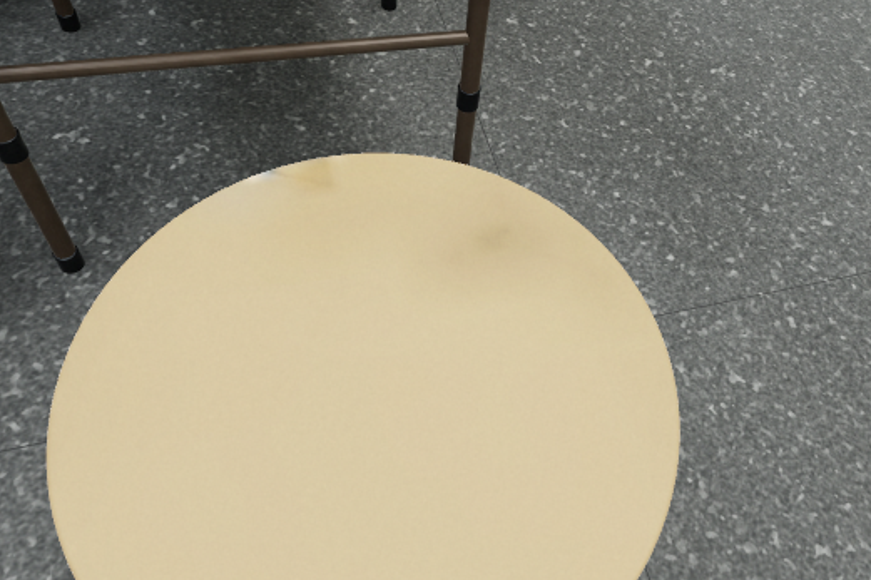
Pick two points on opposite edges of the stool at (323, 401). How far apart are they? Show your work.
True size ≈ 32.7 cm
Edge pixels: (52, 401), (678, 401)
Apparent size = 678 - 52 = 626 px
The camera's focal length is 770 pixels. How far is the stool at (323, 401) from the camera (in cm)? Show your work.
Distance = focal length * true size / apparent size = 770 * 32.7 / 626 = 40.2 cm
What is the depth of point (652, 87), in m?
1.268
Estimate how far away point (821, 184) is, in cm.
120.2
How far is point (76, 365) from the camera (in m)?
0.392
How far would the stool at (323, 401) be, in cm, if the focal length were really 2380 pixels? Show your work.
Distance = focal length * true size / apparent size = 2380 * 32.7 / 626 = 124.3 cm
